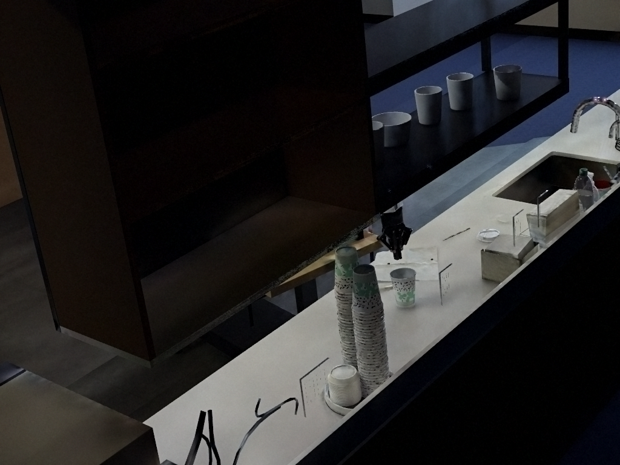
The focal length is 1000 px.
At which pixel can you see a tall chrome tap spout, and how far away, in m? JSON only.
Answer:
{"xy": [574, 118], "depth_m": 4.040}

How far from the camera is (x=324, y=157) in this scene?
2.62 meters

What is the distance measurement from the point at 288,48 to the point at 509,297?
122.5 cm

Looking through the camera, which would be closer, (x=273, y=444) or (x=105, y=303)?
(x=105, y=303)

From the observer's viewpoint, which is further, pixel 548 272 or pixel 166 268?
pixel 548 272

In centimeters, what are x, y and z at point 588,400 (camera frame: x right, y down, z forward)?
(112.0, 67.6, 401.4)

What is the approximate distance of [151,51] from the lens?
1.89m

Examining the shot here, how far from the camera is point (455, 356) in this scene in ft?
10.03

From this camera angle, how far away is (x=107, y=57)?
183.8 cm

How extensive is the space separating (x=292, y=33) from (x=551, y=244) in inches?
54.92

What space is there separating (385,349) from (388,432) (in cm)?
23.6

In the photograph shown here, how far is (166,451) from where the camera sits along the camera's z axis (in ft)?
9.14

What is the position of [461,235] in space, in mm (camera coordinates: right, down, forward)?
(582, 10, 3830)

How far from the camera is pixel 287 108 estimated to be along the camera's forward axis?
2429mm

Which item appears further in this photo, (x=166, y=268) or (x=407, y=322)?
(x=407, y=322)

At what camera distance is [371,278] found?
2718 millimetres

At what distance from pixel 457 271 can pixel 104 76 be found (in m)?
1.76

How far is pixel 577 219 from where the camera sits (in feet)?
11.84

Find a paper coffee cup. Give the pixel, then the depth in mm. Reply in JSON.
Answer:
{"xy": [402, 283], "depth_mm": 3316}
